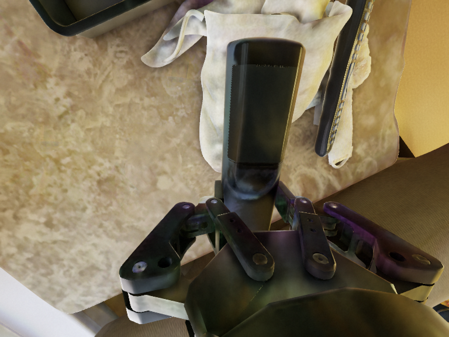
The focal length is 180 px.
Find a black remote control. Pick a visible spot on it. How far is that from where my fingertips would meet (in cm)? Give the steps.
Where the fingertips would meet: pixel (246, 188), depth ≈ 17.5 cm
Black remote control: pixel (333, 105), depth ≈ 22.9 cm
Ahead = object depth - fingertip depth = 22.9 - 17.5 = 5.4 cm
Right of the fingertips ≈ 11.6 cm
Down from the fingertips ≈ -9.9 cm
Straight-line distance = √(ahead² + right² + down²) = √(5.4² + 11.6² + (-9.9)²) = 16.2 cm
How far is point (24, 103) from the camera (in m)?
0.194
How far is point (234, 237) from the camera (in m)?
0.084
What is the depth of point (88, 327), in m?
0.385
